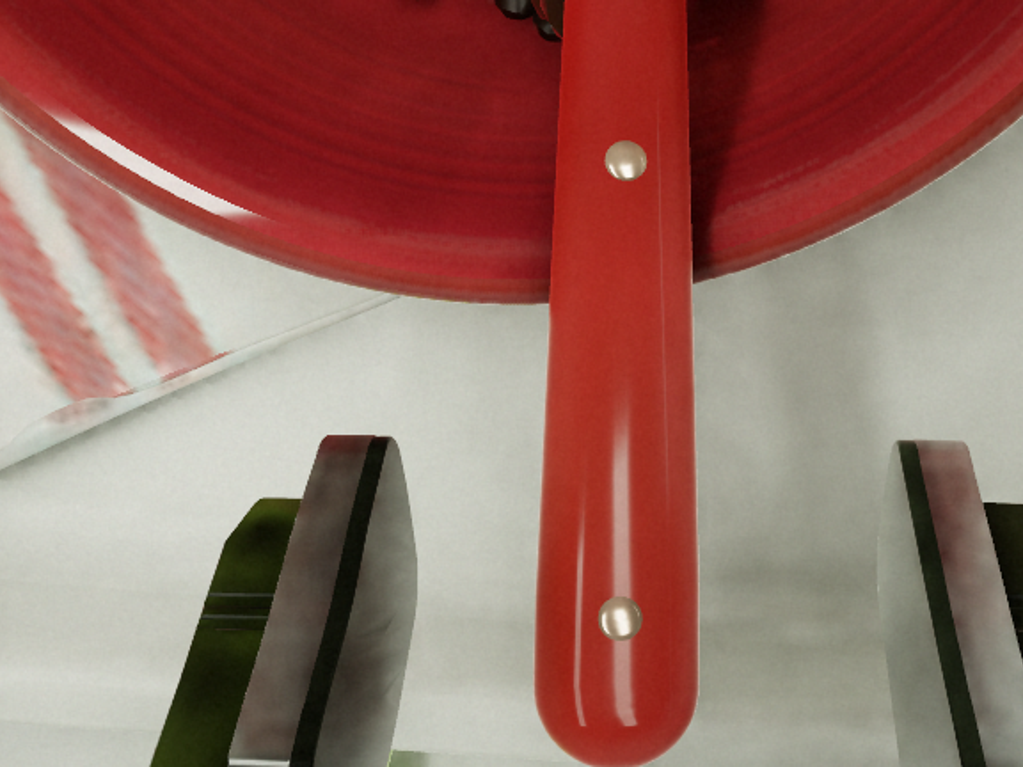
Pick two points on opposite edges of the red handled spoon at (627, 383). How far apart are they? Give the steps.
True span ≈ 1.6 cm
Edges: (545, 383), (693, 383)
Span in the image = 693 − 545 = 148 px
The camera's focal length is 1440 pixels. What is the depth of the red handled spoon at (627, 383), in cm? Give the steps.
Distance from the camera = focal length × true span ÷ span in the image = 1440 × 1.6 ÷ 148 = 15.6 cm
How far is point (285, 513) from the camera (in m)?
0.128
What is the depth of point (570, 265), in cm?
15.6
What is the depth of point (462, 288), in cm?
16.7
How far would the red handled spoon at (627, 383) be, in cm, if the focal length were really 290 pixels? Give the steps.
Distance from the camera = focal length × true span ÷ span in the image = 290 × 1.6 ÷ 148 = 3.1 cm
